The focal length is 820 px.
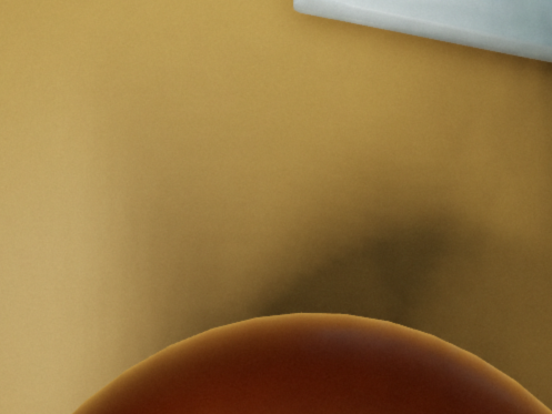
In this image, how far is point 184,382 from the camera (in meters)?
0.079

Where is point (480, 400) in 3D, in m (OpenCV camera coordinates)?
(0.020, 0.019, 0.079)

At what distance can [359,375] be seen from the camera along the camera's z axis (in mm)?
77

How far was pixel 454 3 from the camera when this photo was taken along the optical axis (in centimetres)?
14.8

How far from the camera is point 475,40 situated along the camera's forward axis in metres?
0.150

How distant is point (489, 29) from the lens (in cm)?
14.8

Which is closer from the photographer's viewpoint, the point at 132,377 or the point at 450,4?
the point at 132,377

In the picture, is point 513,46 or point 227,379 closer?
point 227,379

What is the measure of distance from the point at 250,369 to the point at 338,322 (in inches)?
0.55

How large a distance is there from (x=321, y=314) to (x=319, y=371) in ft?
0.054

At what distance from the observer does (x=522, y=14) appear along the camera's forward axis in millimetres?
147

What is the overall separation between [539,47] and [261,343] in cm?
9.2

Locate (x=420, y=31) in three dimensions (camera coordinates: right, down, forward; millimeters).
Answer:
(27, -32, 151)

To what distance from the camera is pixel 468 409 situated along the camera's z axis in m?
0.077

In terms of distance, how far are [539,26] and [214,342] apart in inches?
3.71

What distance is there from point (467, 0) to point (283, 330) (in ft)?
0.285

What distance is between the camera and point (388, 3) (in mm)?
149

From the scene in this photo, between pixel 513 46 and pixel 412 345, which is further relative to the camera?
pixel 513 46

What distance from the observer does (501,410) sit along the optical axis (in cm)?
7.9

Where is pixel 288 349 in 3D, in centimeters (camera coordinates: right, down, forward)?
(0.1, 1.4, 8.1)
